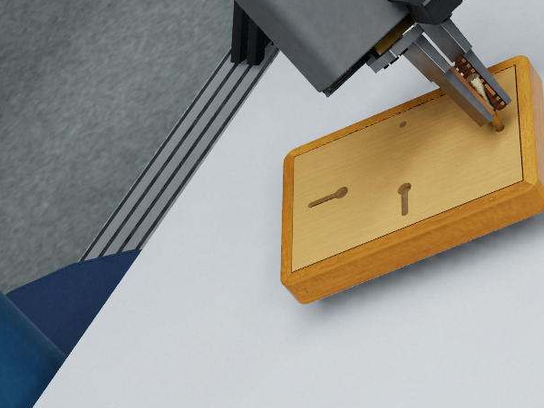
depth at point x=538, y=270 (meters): 1.57
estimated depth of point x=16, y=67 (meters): 3.16
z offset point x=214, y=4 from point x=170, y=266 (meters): 1.28
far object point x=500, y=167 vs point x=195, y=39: point x=195, y=39
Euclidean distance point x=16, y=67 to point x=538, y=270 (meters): 1.67
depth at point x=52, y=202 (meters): 2.94
